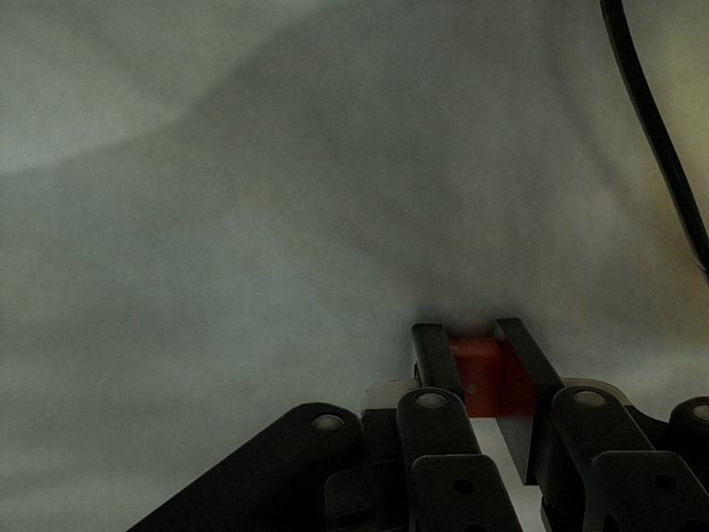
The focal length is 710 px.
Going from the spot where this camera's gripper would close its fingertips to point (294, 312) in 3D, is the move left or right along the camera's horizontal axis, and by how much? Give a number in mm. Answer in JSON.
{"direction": "left", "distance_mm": 40}

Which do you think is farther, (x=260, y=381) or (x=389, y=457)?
(x=260, y=381)

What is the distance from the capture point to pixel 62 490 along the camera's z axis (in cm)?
18.1

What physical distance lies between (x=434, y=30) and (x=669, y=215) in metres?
0.075

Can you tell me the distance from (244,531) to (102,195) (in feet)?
0.282

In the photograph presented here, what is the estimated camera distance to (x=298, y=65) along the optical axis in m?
0.146

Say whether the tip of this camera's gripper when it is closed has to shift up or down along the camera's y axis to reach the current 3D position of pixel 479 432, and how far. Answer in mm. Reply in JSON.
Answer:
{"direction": "down", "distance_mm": 21}

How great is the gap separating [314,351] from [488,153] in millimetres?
61

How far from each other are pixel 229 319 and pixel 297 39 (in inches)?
2.58

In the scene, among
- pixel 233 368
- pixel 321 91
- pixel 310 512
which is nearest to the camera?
pixel 310 512

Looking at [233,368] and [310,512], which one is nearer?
[310,512]

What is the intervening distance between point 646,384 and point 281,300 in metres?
0.093

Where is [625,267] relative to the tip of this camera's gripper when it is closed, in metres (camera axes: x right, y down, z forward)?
(0.040, -0.021, 0.003)

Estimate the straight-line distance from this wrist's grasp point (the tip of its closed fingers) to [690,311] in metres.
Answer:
0.060

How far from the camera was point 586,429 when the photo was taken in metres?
0.114

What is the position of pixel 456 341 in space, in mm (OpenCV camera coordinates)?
(23, 17, 162)

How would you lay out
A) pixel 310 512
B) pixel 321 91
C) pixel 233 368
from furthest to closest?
pixel 233 368
pixel 321 91
pixel 310 512

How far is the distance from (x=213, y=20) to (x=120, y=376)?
88 mm

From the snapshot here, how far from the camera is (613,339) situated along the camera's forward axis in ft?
0.567

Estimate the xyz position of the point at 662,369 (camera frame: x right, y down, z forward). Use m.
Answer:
(0.076, 0.026, 0.176)

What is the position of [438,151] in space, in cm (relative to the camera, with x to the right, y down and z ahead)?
(1.8, -2.5, 15.5)

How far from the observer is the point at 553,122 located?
6.31 inches

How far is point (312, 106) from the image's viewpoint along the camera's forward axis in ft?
0.485

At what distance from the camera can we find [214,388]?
0.583 ft

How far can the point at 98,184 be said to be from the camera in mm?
152

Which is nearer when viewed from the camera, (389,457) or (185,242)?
(389,457)

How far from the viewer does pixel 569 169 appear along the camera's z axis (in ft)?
0.535
